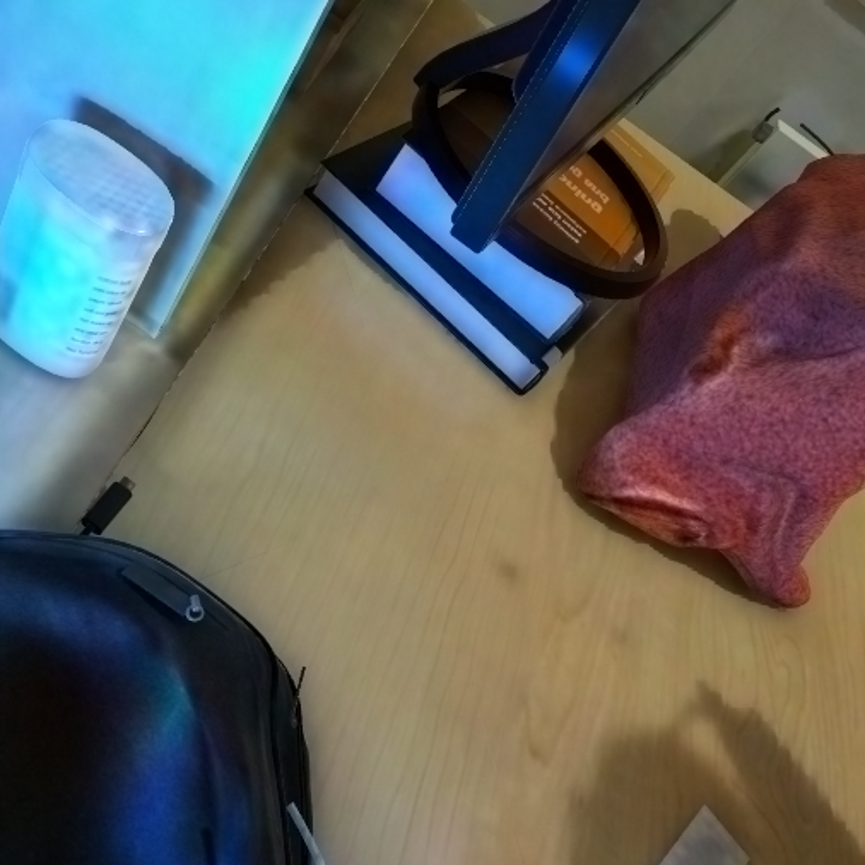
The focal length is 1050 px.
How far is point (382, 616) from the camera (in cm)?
53.5
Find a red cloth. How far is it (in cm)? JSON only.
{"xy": [751, 390], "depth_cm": 63.3}
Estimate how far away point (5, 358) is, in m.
0.500
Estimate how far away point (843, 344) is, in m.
0.631
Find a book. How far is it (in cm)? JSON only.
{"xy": [494, 334], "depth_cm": 68.4}
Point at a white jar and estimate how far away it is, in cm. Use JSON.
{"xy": [55, 255], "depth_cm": 45.6}
